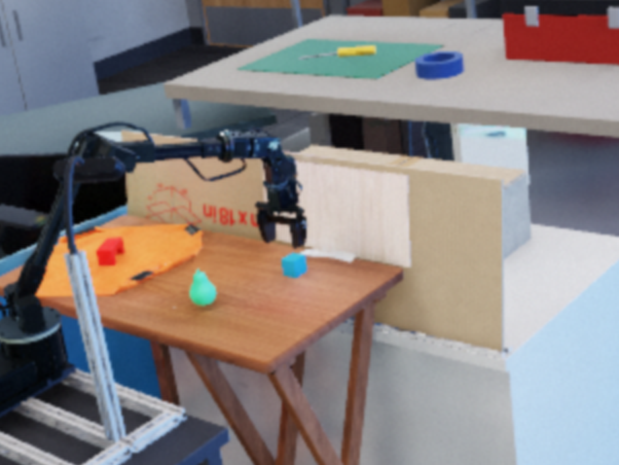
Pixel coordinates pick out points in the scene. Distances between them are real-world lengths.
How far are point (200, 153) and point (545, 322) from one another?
610 millimetres

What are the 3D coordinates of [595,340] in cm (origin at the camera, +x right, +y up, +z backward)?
(49.4, -18.7, -204.2)

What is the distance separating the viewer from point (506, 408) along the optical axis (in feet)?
6.053

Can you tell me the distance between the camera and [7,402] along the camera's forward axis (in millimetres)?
1645

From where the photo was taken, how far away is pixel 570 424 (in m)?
2.011

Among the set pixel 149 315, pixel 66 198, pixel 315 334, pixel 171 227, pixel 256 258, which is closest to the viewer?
pixel 66 198

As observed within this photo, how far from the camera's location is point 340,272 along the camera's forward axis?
187.9 centimetres

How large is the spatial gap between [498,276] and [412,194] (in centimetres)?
18.6

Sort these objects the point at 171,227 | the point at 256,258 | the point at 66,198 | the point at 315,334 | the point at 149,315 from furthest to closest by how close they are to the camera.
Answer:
the point at 171,227
the point at 256,258
the point at 149,315
the point at 315,334
the point at 66,198

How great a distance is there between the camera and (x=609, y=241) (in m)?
2.120

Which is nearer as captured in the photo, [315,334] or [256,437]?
[315,334]

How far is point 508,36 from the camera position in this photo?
272.6 centimetres

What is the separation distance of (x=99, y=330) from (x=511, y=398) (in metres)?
0.687

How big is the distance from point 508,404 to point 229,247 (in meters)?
0.549

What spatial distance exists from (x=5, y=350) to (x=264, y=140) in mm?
500

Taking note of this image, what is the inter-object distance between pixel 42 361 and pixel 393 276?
554 mm

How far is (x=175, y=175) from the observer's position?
2.154m

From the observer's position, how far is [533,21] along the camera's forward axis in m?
2.662

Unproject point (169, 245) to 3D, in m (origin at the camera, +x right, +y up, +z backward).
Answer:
(-0.250, -0.024, -2.078)

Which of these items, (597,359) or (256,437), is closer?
(256,437)

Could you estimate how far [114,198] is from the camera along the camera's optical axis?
114.91 inches

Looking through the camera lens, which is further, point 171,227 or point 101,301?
point 171,227

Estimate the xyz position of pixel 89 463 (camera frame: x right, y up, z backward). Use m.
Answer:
(-0.284, -0.298, -1.501)
